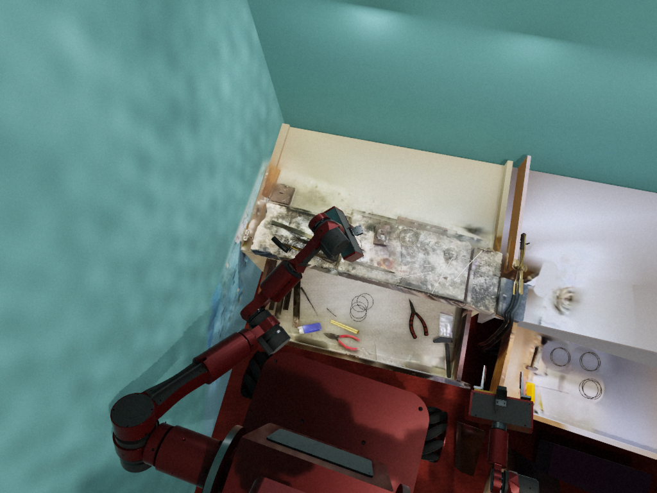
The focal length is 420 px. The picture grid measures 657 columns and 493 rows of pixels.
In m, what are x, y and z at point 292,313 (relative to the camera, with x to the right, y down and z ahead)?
(-0.132, 0.248, 1.549)

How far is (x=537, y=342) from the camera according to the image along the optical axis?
4.601 ft

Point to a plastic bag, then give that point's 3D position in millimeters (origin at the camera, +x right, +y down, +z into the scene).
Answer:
[444, 330], at (409, 298, 1481)

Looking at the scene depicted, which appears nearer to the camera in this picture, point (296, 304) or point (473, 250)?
point (473, 250)

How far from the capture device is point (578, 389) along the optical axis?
136.3cm

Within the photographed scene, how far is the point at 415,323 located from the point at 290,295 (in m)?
0.47

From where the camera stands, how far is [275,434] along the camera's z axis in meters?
0.92

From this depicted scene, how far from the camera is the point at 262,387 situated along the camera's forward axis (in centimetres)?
131.8

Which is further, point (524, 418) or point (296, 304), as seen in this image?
point (296, 304)

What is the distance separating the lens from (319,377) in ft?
4.31

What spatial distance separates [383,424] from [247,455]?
578 millimetres

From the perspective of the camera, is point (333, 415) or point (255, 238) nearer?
point (333, 415)

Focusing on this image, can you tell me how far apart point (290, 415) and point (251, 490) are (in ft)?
2.19

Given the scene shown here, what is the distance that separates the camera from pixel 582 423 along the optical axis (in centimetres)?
134.1

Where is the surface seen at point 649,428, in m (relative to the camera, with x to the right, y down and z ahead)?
(1.014, 0.575, 1.324)

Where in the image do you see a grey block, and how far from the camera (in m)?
[489, 275], 1.344 m

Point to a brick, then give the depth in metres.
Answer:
[407, 223], 1.404 metres

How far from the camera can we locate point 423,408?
1.27 metres

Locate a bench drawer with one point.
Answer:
(388, 339)

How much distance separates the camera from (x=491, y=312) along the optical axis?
4.312 ft

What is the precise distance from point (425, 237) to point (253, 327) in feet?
2.05
